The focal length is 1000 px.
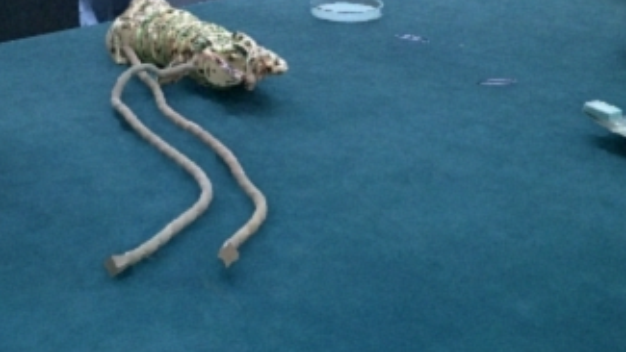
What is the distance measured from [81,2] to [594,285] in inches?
31.01

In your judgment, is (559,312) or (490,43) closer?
(559,312)

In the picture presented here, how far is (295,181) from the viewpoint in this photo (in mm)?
534

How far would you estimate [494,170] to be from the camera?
1.832 ft

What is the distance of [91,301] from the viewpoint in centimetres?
41.5

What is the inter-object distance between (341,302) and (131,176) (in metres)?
0.163

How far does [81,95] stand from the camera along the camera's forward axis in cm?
64.5

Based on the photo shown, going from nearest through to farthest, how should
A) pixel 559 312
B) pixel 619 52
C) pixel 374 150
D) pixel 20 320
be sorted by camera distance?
1. pixel 20 320
2. pixel 559 312
3. pixel 374 150
4. pixel 619 52

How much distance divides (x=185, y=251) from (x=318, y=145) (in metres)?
0.147

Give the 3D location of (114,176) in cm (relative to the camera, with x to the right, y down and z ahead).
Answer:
(-10.7, 0.0, 53.1)

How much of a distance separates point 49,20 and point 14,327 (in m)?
0.619

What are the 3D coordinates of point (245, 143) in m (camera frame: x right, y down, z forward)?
(-0.039, -0.019, 0.580)

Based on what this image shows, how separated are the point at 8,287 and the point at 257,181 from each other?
0.514ft

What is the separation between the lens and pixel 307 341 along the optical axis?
0.396 meters

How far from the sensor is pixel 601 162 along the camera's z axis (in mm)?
574

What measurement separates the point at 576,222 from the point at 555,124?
13.5 centimetres

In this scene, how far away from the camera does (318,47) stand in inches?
29.88

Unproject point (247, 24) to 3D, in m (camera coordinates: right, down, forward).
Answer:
(-0.053, -0.124, 0.812)

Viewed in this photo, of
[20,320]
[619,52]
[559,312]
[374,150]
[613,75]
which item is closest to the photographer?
[20,320]

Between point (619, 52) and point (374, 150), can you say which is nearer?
point (374, 150)

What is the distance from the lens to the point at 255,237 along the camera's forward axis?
0.474 m

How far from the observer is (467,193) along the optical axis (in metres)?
0.530
